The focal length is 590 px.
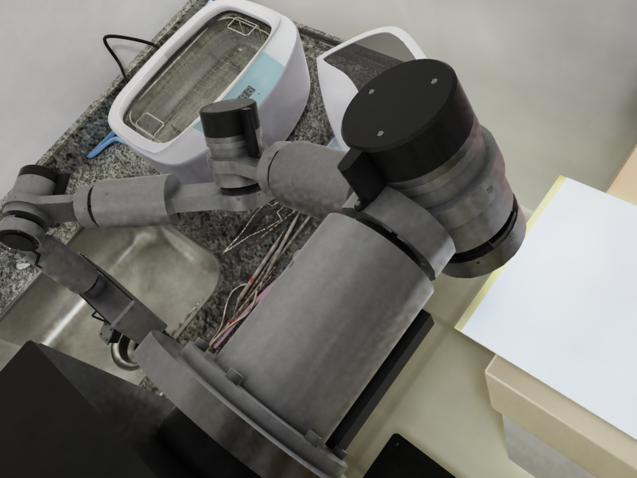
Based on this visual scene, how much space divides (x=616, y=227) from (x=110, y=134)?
85.8 cm

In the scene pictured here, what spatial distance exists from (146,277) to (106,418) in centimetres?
82.5

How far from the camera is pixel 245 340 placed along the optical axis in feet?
1.075

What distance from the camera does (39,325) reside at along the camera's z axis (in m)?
1.037

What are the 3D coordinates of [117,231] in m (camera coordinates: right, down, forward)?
(-0.369, -0.013, 1.074)

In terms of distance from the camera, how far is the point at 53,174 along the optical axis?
0.731 meters

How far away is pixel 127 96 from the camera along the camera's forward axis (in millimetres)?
879

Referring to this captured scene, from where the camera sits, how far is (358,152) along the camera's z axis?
1.084ft

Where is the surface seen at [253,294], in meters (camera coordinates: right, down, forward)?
(-0.094, 0.079, 0.837)

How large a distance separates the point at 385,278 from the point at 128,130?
0.626 metres

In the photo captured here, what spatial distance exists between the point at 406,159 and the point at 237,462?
0.184 meters

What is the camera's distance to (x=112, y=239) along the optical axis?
1.073 meters

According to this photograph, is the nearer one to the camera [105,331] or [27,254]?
[27,254]

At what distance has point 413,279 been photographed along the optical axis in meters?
0.333

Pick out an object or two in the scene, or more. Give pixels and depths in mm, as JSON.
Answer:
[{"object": "wire basket", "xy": [255, 27], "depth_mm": 877}, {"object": "thin metal instrument", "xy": [215, 338], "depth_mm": 818}, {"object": "black power cord", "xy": [105, 43], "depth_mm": 1039}, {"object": "dental scaler", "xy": [256, 274], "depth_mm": 852}]

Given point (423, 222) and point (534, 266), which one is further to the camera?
point (534, 266)

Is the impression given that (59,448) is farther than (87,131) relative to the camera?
No

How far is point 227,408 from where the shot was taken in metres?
0.271
